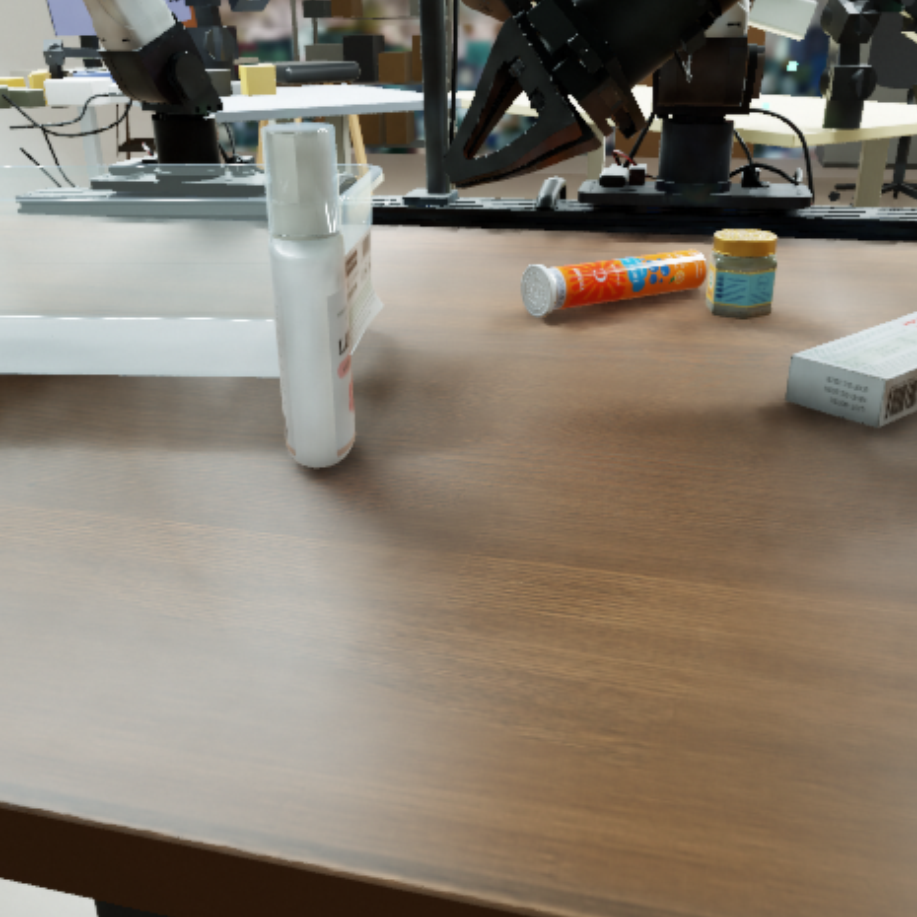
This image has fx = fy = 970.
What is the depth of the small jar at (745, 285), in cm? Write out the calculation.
Actual span: about 4.0 cm
Edges: (708, 283), (772, 288)
Span in pixels = sqrt((772 - 708)^2 + (288 - 283)^2) = 64 px
Depth = focal length * actual span / span in pixels = 970 * 4.0 / 64 = 60.6 cm
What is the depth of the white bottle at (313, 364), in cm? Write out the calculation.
Actual span: about 9.6 cm
Edges: (306, 241), (319, 466)
Span in pixels = sqrt((319 - 306)^2 + (466 - 241)^2) = 225 px
Depth = focal length * actual span / span in pixels = 970 * 9.6 / 225 = 41.4 cm
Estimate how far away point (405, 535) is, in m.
0.37
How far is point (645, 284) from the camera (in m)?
0.66
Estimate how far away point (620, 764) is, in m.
0.26
